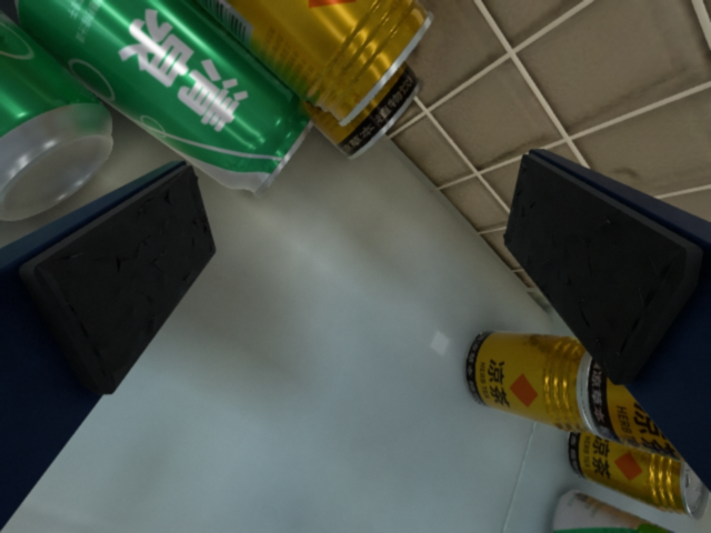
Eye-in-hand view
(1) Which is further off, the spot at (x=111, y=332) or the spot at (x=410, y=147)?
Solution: The spot at (x=410, y=147) sits farther back.
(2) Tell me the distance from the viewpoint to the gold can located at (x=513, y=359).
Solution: That's 25.1 cm.
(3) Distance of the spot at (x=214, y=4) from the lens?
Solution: It's roughly 12.8 cm from the lens.
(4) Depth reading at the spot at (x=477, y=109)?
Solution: About 22.9 cm.
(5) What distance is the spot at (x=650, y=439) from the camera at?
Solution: The depth is 18.5 cm.
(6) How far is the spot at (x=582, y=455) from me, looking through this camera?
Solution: I'd estimate 33.4 cm.
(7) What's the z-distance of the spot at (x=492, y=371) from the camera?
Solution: It's 26.1 cm away.
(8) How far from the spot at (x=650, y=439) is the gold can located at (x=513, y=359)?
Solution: 8.3 cm
